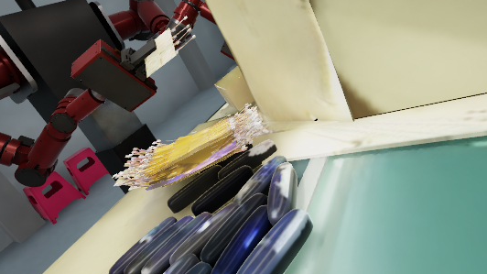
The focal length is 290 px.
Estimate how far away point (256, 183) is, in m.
0.364
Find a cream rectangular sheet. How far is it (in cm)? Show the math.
Pixel: (165, 60)
Endpoints: (146, 73), (195, 35)
Size in pixels = √((195 − 146)² + (73 − 35)²) = 62 px
Actual size ≈ 11.9 cm
Distance = focal length × actual size ÷ size in pixels = 290 × 11.9 ÷ 62 = 55.7 cm
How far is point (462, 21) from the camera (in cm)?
30.3
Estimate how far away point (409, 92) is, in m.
0.364
